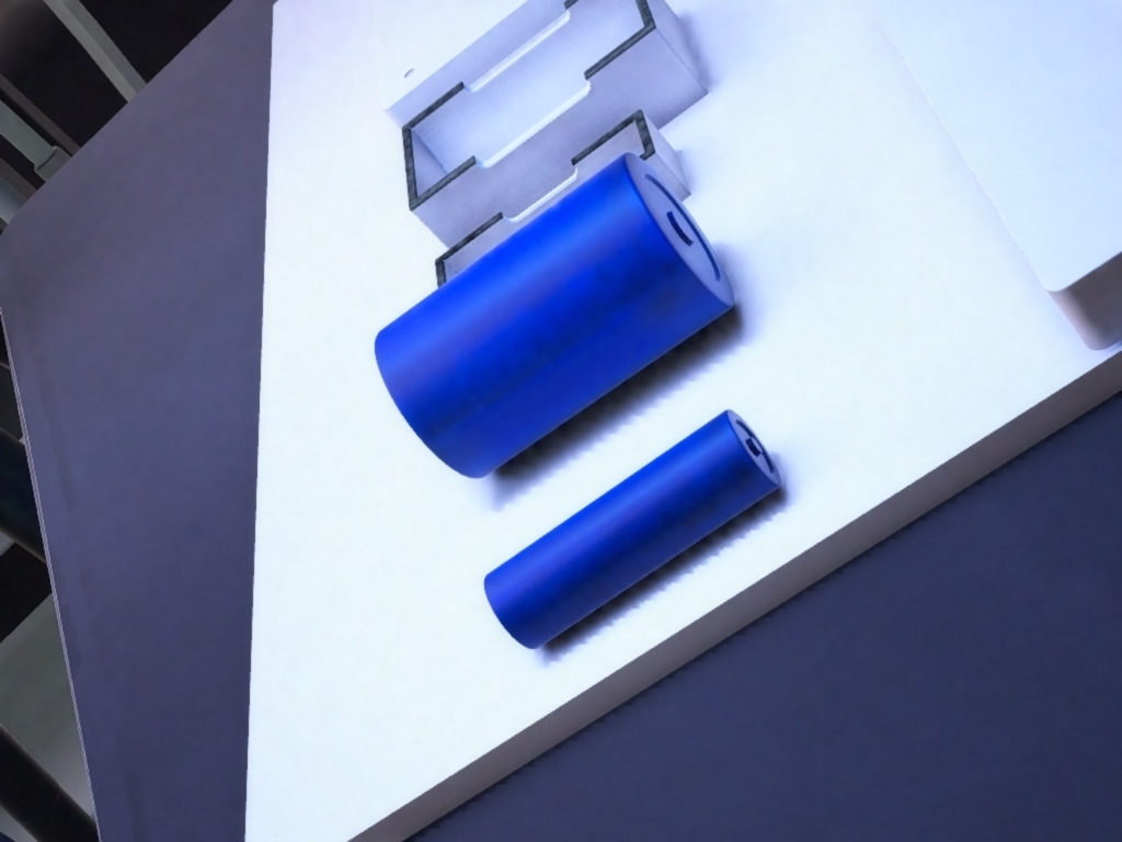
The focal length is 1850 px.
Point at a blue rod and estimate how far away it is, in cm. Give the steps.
Position in the image: (691, 508)
Opposite edges: (497, 619), (761, 442)
Apparent span = √((761 - 497)² + (619 - 442)²) = 318 px
Real span ≈ 5.1 cm
Depth = focal length · real span / apparent span = 1850 · 5.1 / 318 = 29.7 cm
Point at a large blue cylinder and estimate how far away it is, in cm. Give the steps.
Position in the image: (628, 308)
Opposite edges: (407, 423), (693, 219)
Apparent span = √((693 - 407)² + (423 - 219)²) = 351 px
Real span ≈ 6.3 cm
Depth = focal length · real span / apparent span = 1850 · 6.3 / 351 = 33.2 cm
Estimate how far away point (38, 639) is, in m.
1.87
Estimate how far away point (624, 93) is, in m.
0.39
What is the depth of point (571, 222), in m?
0.32
